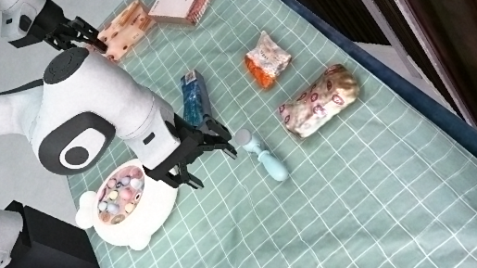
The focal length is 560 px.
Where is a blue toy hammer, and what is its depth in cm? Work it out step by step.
Pixel: (273, 168)
Edges: (237, 130), (287, 176)
Span in the image = √((287 − 237)² + (176 − 130)²) = 68 px
Real span ≈ 13.0 cm
Depth = focal length × real span ÷ span in the image = 560 × 13.0 ÷ 68 = 107.1 cm
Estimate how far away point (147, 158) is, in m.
0.84
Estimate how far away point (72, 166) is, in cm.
80.4
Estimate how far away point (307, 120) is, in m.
1.05
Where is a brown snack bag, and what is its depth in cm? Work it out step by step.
Pixel: (322, 94)
Edges: (287, 128), (353, 76)
Span in the image = √((353 − 287)² + (128 − 76)²) = 84 px
Real span ≈ 15.7 cm
Depth = focal length × real span ÷ span in the image = 560 × 15.7 ÷ 84 = 104.7 cm
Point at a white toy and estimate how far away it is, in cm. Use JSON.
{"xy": [131, 217], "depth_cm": 116.6}
